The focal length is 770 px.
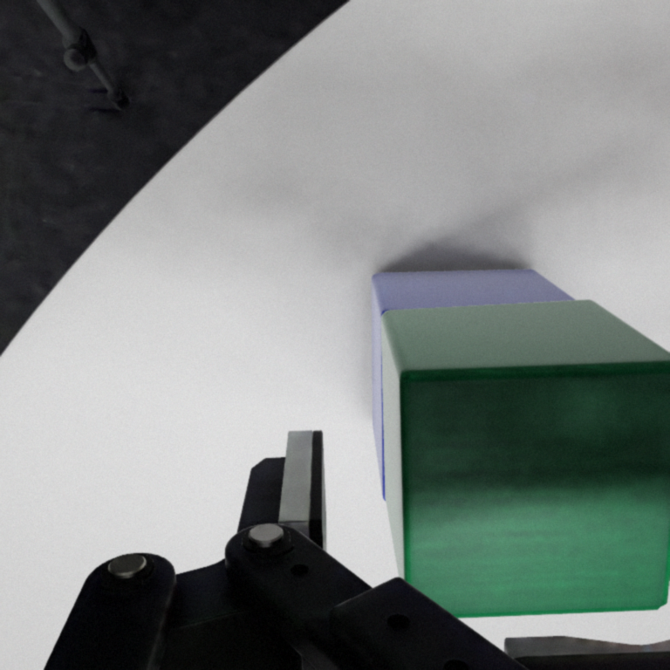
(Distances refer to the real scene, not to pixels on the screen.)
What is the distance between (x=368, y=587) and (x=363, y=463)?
14.5 cm

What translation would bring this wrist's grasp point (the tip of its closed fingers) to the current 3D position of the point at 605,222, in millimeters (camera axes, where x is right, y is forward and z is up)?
(43, 59, 57)

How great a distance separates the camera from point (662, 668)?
0.086 meters

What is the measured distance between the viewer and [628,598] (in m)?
0.143

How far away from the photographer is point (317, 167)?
220 mm

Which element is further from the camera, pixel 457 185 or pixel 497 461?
pixel 457 185

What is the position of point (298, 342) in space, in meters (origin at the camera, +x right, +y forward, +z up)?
(-0.011, 0.234, -0.002)

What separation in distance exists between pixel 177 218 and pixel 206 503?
0.091 metres

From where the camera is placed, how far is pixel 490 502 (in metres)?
0.137

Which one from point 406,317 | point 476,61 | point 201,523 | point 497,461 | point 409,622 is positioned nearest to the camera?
point 409,622

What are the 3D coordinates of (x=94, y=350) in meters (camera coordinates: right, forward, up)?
(-0.073, 0.233, -0.005)

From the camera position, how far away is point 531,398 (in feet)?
0.432

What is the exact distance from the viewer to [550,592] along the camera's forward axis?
0.467 feet

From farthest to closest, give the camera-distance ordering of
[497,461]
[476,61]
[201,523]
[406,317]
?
[201,523] > [476,61] > [406,317] > [497,461]

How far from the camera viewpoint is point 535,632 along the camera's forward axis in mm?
263

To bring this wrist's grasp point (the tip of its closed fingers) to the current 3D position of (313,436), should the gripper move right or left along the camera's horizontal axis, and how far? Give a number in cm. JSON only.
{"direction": "left", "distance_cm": 4.0}

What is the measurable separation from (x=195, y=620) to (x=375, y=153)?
0.150 metres

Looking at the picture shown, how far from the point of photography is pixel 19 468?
0.243 metres

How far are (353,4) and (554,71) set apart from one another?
0.058 metres

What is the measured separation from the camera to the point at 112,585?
0.330 feet

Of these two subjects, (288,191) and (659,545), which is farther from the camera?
(288,191)

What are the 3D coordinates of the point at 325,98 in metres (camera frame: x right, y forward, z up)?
(-0.003, 0.215, 0.066)

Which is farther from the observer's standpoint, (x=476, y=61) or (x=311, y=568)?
(x=476, y=61)

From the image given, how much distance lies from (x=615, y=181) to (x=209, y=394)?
0.135 metres

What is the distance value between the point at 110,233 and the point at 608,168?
0.145 metres

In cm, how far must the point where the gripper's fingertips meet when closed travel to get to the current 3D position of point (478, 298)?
4.0

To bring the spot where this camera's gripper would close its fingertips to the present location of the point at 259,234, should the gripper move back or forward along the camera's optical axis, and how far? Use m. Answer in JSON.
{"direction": "forward", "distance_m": 0.058}
